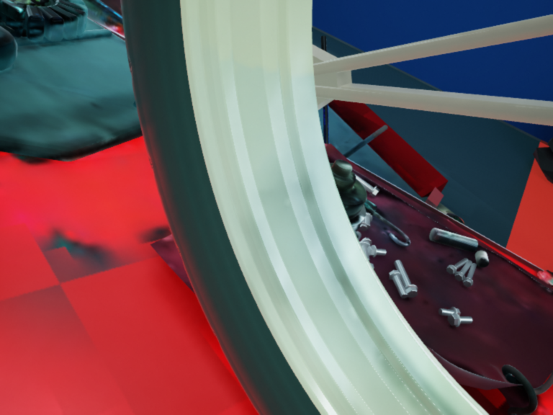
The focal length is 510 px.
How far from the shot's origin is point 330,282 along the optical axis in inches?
9.12

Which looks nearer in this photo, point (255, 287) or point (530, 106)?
point (530, 106)

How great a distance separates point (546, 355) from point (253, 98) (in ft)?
1.163

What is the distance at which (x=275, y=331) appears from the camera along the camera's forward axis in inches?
9.14

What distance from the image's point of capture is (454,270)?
0.474 m

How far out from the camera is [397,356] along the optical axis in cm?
22.8

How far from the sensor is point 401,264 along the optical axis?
45.1 cm

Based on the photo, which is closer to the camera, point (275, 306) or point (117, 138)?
point (275, 306)

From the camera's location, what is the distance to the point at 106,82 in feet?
1.771

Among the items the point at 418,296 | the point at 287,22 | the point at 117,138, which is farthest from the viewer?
the point at 117,138

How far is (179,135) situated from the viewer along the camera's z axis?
223 mm

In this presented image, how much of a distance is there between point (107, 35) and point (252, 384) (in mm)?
531

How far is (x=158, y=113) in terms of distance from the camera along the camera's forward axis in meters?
0.223

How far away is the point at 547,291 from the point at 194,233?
404 mm

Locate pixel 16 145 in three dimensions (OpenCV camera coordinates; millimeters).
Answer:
(-212, -51, 414)

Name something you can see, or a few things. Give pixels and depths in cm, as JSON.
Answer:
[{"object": "motorcycle wheel", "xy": [255, 113], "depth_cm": 21.7}, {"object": "silver cylinder", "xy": [460, 241], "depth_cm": 50.6}, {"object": "loose bolt", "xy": [399, 284], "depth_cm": 42.9}]

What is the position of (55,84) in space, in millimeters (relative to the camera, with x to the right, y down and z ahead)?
(-219, -122, 504)

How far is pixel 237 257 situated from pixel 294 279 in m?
0.028
